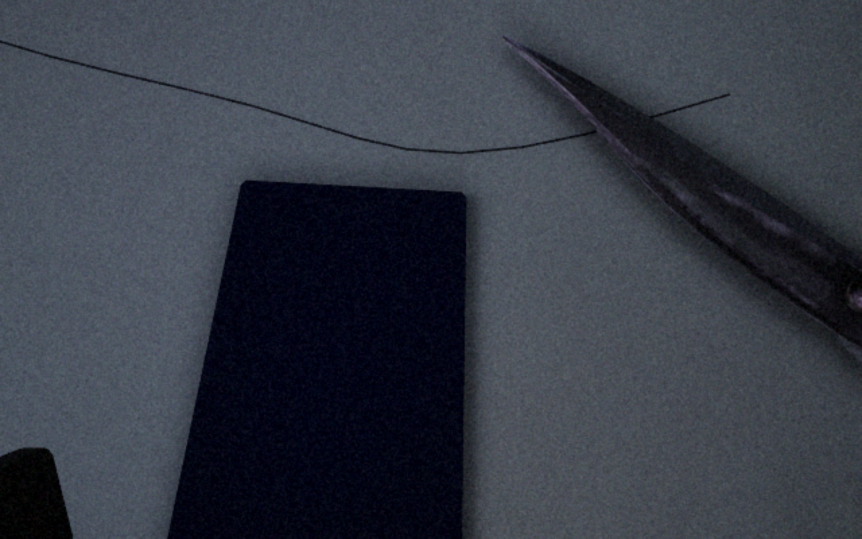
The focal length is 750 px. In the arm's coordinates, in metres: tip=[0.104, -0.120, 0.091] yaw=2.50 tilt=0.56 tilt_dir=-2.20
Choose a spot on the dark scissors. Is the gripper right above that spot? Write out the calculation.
Dark scissors: at (752, 239)
Going straight down, the gripper lands at: (448, 417)
Gap right in the picture ≈ 0.092 m
Gap up in the picture ≈ 0.052 m
Picture right, in the arm's axes = (cos(yaw), sin(yaw)) = (cos(2.50), sin(2.50)) = (-0.801, 0.598)
Picture up, in the arm's axes = (-sin(yaw), cos(yaw)) = (-0.598, -0.801)
Move = gap right × picture right + gap up × picture up = 0.092 × (-0.801, 0.598) + 0.052 × (-0.598, -0.801) = (-0.105, 0.013) m
Target = tip + move = (0.104, -0.120) + (-0.105, 0.013) = (-0.001, -0.107) m
Length of the move = √((-0.105)² + 0.013²) = 0.106 m
Lined up (within 0.02 m)? 0.106 ≥ 0.02, so no
